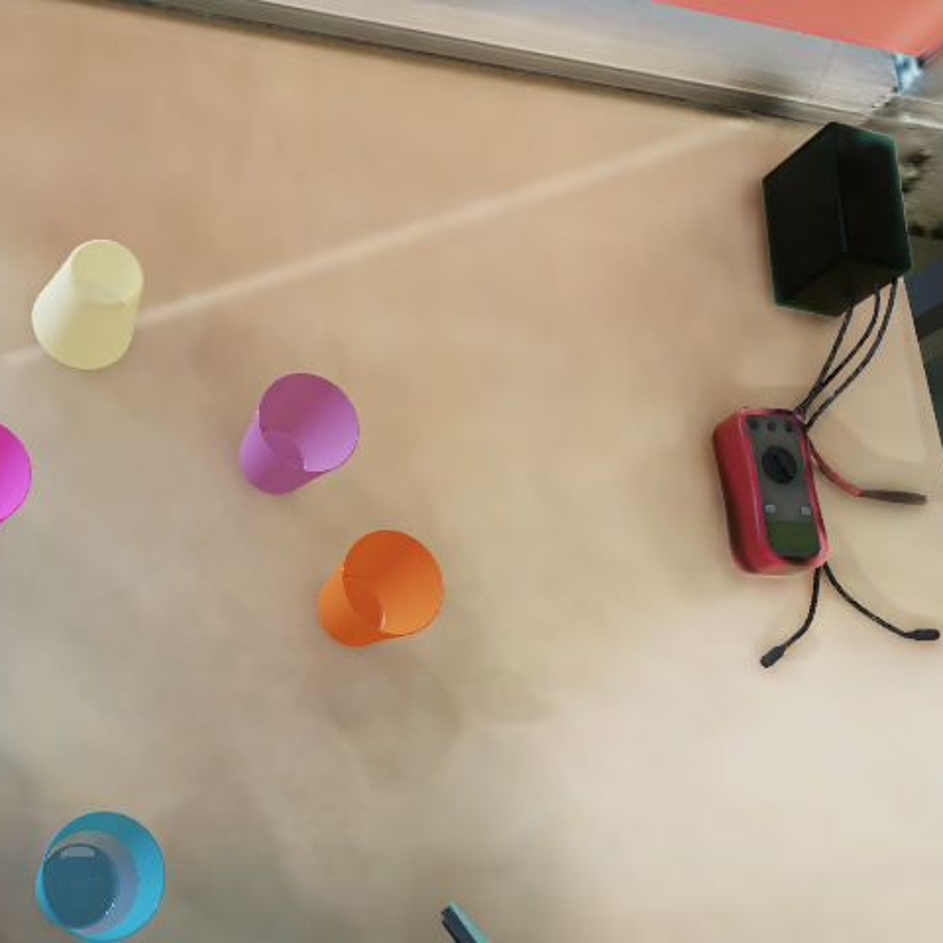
How far away does the pale yellow plastic cup near (101,321) sit from the point where this was shot?
a: 4664 mm
b: 483 mm
c: 2191 mm
d: 1029 mm
d
how wide the red multimeter near (749,482) is?
a: 127 mm
b: 77 mm
c: 210 mm
b
Can you tell how far the purple plastic cup near (297,429) is from the camera?
a: 1113 mm
b: 4045 mm
c: 2122 mm
a
